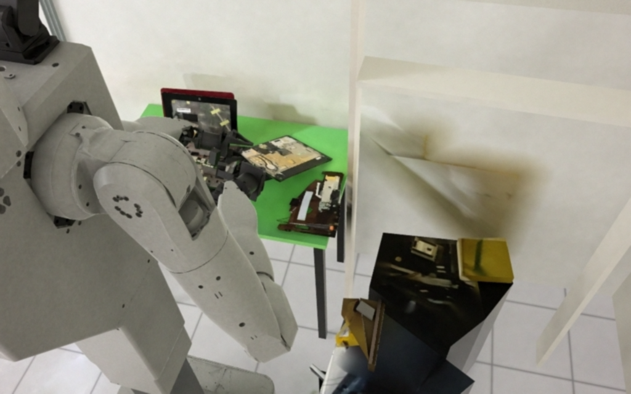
Operator: Does the camera see the yellow carton @ [488, 265] from a shorter distance than pixel [550, 2]?
Robot: nope
Operator: what depth is the brown laptop bottom cover @ [320, 202] at
[m] Leave out the unit.
Robot: 1.6
Operator: The brown laptop bottom cover @ [320, 202] is how far from the yellow carton @ [488, 265], in m? Leave out the unit.
Robot: 0.5
Operator: distance camera pixel [193, 140]
[m] Leave out the unit.
Robot: 1.6
